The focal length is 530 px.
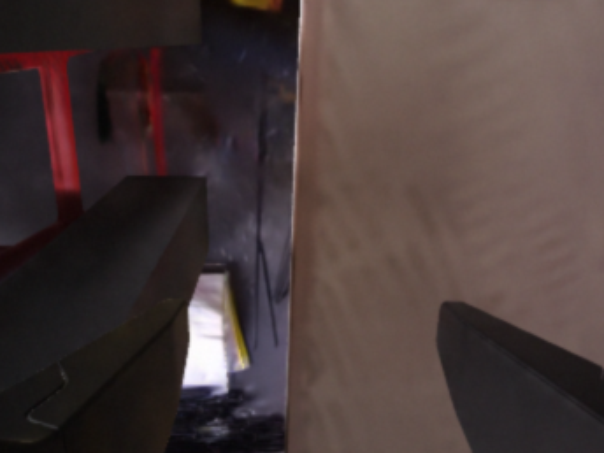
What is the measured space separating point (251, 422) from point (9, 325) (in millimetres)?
728

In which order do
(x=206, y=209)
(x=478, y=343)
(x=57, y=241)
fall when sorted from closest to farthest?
(x=478, y=343)
(x=57, y=241)
(x=206, y=209)

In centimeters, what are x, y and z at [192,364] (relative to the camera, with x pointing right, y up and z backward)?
(-21.3, -26.7, -101.9)

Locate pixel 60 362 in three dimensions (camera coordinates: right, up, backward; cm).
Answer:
(-3.4, -1.9, -7.3)

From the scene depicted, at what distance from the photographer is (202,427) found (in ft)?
3.50

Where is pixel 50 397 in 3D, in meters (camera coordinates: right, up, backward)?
(-0.031, -0.021, -0.063)

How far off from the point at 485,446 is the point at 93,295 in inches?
18.08

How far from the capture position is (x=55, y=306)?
1.531 ft

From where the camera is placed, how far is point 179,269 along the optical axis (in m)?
0.69

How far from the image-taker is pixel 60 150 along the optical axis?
0.75 meters

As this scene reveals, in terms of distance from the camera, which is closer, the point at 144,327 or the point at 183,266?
the point at 144,327

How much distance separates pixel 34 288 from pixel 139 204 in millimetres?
281

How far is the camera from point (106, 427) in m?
0.07

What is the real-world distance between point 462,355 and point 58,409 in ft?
0.22

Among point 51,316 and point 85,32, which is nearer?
point 85,32

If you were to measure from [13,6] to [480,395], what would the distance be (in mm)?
274

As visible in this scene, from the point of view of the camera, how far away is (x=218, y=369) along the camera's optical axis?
102.5 centimetres

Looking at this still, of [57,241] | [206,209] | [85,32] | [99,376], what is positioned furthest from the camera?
[206,209]

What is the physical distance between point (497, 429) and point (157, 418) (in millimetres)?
54

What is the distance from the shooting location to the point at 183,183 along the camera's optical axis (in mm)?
880

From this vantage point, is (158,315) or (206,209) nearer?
(158,315)

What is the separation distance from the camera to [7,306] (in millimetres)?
464

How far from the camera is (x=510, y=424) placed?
0.267 feet
